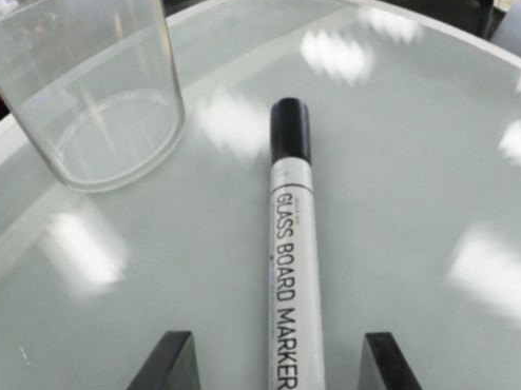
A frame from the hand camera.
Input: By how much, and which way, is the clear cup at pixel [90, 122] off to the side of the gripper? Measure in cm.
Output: left: 6.9 cm
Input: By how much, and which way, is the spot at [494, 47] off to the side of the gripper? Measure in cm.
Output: right: 17.9 cm
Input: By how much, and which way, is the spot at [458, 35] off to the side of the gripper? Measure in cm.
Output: right: 14.8 cm
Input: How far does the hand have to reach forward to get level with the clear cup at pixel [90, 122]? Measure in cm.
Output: 3.2 cm
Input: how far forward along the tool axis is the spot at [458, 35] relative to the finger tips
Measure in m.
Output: 0.186 m
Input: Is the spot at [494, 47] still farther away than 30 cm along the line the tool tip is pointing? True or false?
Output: false
